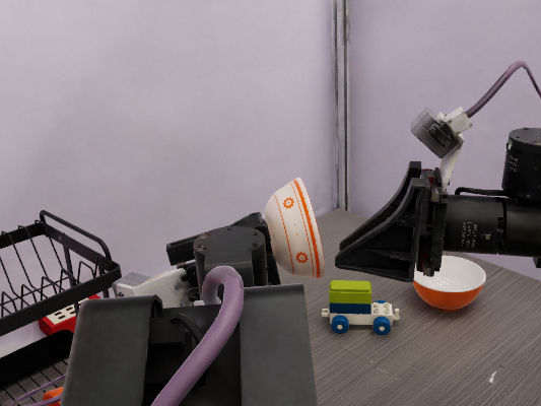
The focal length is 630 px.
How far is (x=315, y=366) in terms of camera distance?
903 mm

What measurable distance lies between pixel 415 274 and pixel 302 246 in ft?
1.47

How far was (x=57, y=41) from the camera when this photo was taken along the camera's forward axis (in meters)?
0.93

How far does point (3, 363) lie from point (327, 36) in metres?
0.87

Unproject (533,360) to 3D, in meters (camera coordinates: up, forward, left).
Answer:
(-0.222, 0.889, -0.370)

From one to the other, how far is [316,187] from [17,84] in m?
0.70

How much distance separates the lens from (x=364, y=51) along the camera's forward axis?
128.5 cm

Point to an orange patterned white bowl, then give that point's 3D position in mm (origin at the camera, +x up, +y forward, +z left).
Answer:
(296, 251), at (-50, 654, -28)

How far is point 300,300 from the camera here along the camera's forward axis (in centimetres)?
24.6

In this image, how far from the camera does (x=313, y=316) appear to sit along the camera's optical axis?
1022 millimetres

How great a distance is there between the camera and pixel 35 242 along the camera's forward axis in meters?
0.99

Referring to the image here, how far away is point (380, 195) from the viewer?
137.3 centimetres

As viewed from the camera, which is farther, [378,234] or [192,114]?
[192,114]

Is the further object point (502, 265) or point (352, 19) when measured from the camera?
point (352, 19)

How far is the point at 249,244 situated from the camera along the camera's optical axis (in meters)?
0.49

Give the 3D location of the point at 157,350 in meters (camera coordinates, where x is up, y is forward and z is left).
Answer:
(-0.060, 0.255, 0.046)

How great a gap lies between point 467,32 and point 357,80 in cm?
27.4

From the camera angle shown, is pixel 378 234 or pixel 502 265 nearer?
pixel 378 234
